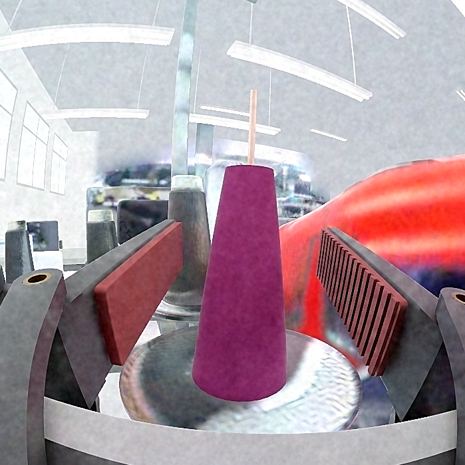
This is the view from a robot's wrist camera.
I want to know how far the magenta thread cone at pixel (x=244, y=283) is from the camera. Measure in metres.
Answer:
In this image, the depth of the magenta thread cone at pixel (x=244, y=283) is roughly 0.109 metres.
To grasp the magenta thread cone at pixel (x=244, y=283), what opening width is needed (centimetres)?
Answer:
For the magenta thread cone at pixel (x=244, y=283), the width is 3.4 centimetres.
